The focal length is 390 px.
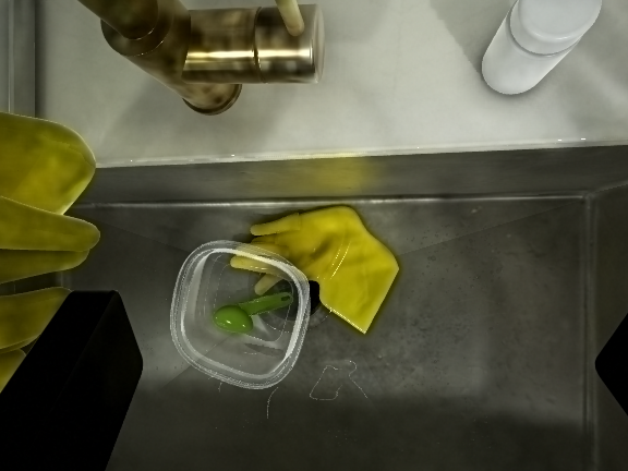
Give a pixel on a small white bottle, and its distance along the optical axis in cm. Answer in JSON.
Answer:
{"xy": [524, 35], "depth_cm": 19.3}

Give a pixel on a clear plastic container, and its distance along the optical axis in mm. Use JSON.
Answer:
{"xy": [228, 352], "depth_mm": 520}

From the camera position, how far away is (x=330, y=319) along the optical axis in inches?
20.36

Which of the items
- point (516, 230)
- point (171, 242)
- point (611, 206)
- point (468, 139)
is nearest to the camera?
point (468, 139)

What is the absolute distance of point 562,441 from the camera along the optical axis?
0.461m

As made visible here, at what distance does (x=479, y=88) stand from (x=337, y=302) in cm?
32.0

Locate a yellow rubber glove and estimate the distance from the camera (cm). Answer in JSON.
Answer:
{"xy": [316, 246], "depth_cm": 50.4}

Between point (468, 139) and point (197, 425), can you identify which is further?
point (197, 425)

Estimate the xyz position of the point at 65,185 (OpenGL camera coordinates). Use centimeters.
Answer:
(-15.0, 3.0, -23.3)

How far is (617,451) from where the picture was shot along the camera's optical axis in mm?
410

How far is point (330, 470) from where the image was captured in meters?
0.506

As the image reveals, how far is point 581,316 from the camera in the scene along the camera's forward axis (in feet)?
1.499

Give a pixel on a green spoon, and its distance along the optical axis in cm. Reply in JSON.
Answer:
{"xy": [239, 318], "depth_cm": 50.9}

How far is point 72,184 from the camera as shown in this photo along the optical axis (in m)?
0.237

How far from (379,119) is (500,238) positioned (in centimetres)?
28.4

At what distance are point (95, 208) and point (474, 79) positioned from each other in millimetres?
524

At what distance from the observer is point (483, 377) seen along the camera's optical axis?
47.8 cm

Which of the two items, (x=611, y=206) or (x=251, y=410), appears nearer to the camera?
(x=611, y=206)

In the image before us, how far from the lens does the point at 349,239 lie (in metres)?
0.499

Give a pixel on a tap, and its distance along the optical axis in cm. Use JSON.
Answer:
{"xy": [228, 60], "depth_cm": 21.4}

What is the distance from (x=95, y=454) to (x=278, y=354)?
48.9 centimetres

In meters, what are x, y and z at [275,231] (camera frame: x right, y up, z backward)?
(-0.050, 0.005, -0.503)
